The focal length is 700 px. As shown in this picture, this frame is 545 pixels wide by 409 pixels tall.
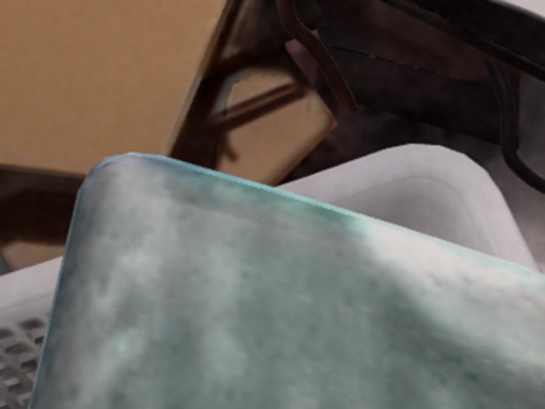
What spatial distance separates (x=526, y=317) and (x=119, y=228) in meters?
0.054

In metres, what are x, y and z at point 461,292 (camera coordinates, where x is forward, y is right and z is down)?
(0.089, 0.025, 0.011)

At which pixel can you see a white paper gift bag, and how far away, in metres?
[468,7], 0.273 metres

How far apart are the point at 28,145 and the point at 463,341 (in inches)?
9.44

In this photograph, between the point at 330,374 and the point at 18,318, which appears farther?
the point at 18,318

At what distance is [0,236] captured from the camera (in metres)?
0.330

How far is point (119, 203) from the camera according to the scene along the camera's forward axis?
98 millimetres

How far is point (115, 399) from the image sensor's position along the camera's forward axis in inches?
3.40

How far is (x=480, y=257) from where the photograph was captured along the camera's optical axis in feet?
0.305

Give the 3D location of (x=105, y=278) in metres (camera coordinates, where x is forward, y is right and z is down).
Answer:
(0.093, -0.021, 0.009)

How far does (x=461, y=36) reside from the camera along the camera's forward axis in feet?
0.840

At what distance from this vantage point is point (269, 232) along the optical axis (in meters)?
0.094

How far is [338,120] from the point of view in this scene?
16.69 inches

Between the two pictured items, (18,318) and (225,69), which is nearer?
(18,318)

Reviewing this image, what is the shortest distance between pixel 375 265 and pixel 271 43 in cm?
24.0

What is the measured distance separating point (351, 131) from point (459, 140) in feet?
0.213

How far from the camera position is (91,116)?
292 mm
